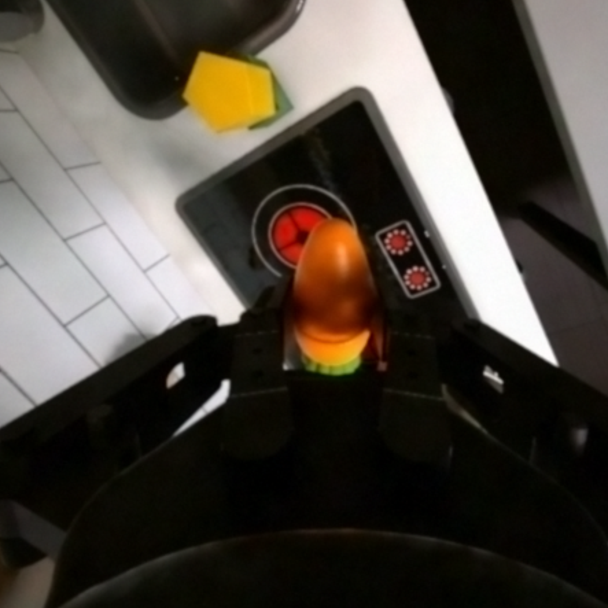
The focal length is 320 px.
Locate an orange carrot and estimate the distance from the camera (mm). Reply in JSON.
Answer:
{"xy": [335, 268], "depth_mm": 117}

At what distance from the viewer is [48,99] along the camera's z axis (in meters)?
0.25

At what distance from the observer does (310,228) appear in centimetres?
26.2

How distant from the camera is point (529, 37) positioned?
23.7 centimetres

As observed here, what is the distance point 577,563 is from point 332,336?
0.09 metres

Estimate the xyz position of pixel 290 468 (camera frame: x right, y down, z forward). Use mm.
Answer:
(-1, 25, 62)

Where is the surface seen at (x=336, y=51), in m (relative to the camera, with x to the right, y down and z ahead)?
(0.024, -0.177, 0.185)

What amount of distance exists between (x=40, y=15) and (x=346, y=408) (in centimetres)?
34.2

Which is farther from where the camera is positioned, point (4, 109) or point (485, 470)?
point (4, 109)

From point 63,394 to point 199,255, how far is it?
0.24 metres

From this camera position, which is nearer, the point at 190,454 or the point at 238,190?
the point at 190,454

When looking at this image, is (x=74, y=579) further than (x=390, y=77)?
No

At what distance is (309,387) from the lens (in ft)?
0.27

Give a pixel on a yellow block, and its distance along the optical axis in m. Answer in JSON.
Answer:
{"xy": [217, 81], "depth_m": 0.149}

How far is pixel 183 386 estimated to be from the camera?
117 mm

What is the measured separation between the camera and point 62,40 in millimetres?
224

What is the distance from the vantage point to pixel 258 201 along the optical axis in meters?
0.26

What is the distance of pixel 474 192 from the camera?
21.9 cm

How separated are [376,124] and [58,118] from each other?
0.26 metres
